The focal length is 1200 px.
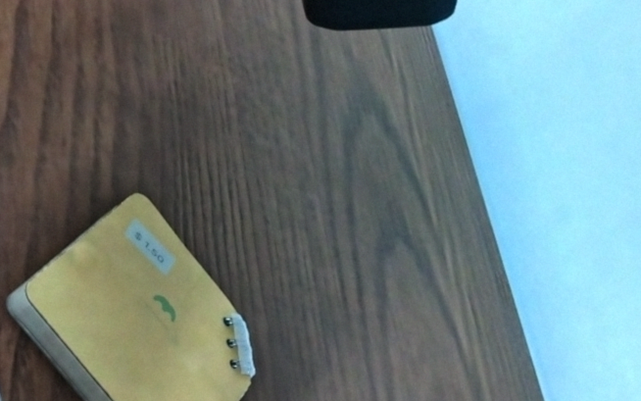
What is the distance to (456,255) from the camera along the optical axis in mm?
644

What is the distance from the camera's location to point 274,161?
1.801ft

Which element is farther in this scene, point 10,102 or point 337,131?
point 337,131

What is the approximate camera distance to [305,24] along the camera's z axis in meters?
0.64

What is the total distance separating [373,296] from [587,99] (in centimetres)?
20.7

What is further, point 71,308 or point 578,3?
point 578,3

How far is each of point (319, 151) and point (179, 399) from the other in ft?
0.68

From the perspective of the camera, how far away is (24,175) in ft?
1.37

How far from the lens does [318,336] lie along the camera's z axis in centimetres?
50.6

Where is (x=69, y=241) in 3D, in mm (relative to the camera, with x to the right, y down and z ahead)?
(-87, 14, 418)

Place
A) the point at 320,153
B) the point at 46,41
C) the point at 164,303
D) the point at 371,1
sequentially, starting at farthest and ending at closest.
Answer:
the point at 320,153 > the point at 46,41 > the point at 164,303 > the point at 371,1

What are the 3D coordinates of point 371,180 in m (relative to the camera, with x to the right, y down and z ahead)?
(0.026, -0.010, 0.612)

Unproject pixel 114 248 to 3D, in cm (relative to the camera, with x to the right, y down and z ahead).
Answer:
(-7.1, 1.7, 41.5)

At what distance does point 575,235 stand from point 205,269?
266mm

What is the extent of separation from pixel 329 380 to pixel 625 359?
0.20m

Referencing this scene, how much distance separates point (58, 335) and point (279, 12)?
0.29 metres

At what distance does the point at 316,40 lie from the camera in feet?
2.11

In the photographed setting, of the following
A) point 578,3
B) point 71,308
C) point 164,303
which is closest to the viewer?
point 71,308

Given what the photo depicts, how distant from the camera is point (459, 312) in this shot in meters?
0.61

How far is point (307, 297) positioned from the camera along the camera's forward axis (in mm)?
514

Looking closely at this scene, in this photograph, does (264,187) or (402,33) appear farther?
(402,33)

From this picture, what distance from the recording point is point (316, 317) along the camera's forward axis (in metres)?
0.51

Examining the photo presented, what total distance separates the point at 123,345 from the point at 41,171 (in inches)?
2.89
